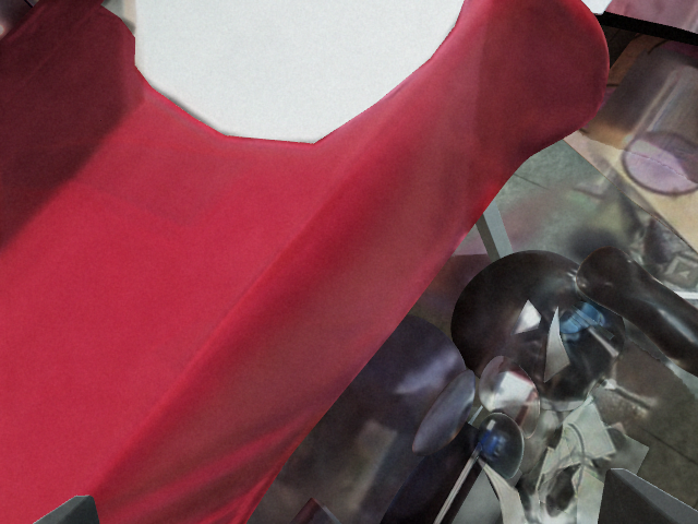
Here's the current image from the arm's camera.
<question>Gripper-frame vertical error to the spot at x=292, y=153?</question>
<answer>1.3 cm up.</answer>
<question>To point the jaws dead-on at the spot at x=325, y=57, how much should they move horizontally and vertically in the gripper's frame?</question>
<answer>1.3 cm left, 5.8 cm up.</answer>
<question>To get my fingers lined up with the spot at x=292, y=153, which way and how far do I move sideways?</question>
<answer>2.9 cm left.</answer>
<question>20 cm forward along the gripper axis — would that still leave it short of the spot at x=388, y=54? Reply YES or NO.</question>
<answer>YES.</answer>
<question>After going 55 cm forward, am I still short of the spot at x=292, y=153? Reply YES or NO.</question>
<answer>NO.</answer>
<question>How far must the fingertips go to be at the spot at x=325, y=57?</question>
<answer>28.7 cm.</answer>
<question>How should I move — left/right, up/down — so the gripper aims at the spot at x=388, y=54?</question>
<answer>2.2 cm right, 6.1 cm up.</answer>
